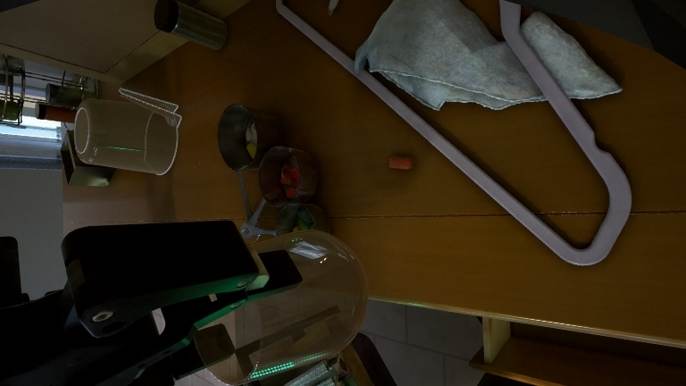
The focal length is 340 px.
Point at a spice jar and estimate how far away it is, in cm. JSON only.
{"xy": [196, 30], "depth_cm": 47.2}
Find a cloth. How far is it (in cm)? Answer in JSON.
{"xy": [455, 71], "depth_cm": 27.1}
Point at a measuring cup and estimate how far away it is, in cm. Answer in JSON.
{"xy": [306, 188], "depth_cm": 38.4}
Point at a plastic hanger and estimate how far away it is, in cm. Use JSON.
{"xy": [623, 198], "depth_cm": 22.5}
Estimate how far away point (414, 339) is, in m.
1.27
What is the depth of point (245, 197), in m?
0.43
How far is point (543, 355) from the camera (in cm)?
60.8
